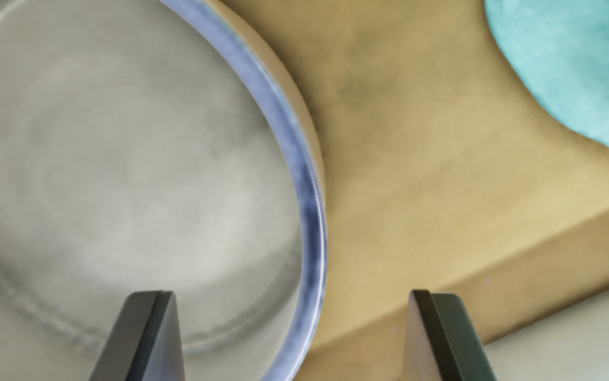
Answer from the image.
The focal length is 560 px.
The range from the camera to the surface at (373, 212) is twelve centimetres.
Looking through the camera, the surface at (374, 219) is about twelve centimetres away.
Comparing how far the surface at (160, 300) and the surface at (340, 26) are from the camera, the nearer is the surface at (160, 300).
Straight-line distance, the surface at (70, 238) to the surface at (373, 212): seven centimetres.
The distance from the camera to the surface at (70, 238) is thirteen centimetres.
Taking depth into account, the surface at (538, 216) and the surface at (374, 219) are three centimetres apart.
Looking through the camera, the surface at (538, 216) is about eleven centimetres away.
